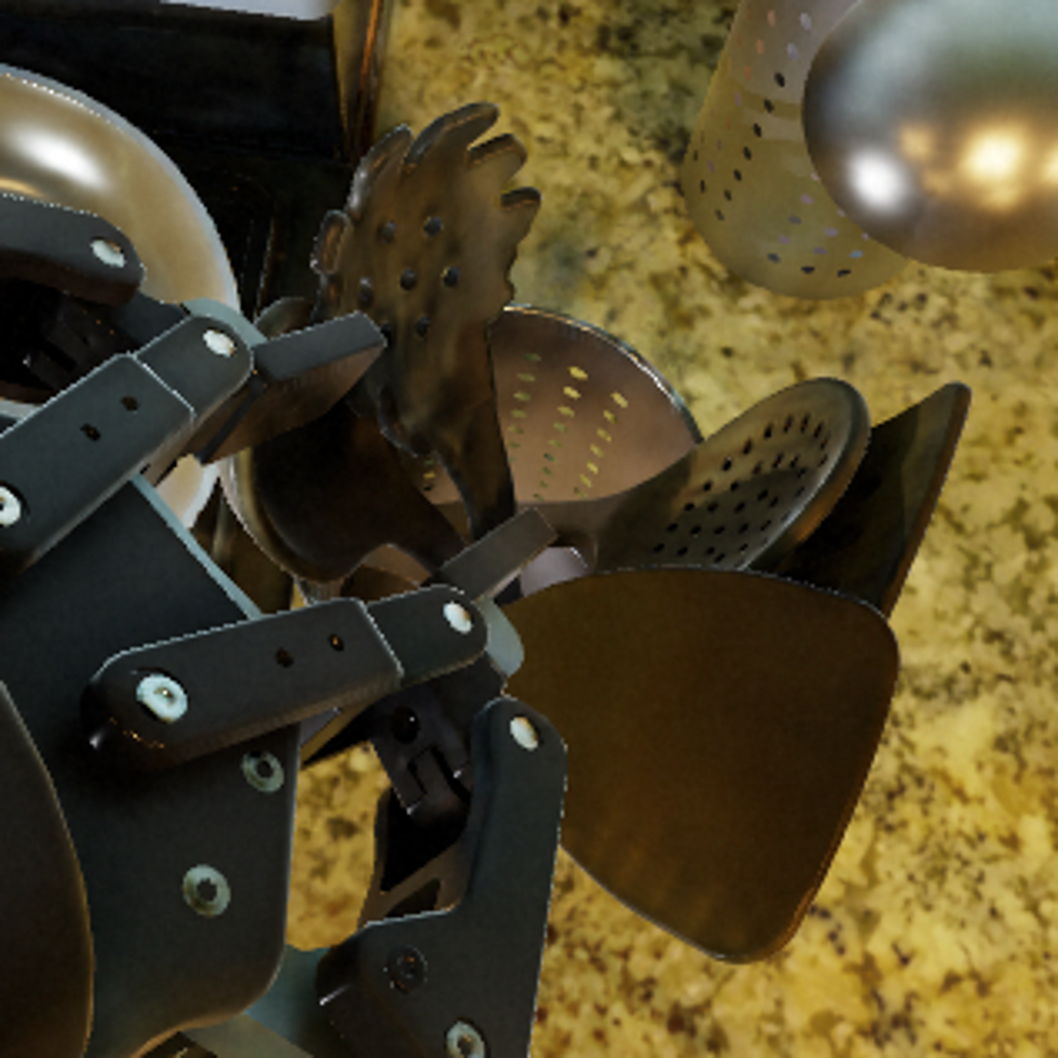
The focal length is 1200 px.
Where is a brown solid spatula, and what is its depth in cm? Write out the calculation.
Location: (685, 719)
Edges: (615, 900), (726, 568)
Apparent size = sqrt((726 - 615)**2 + (900 - 568)**2) = 350 px
Actual size ~ 7.1 cm
Depth = focal length * actual size / apparent size = 1200 * 7.1 / 350 = 24.3 cm
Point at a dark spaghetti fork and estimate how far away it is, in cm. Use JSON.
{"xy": [378, 275], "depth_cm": 31.1}
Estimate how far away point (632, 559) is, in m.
0.317
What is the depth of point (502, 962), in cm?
13.3
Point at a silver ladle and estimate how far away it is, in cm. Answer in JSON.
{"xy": [1026, 88], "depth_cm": 29.8}
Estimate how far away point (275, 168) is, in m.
0.552
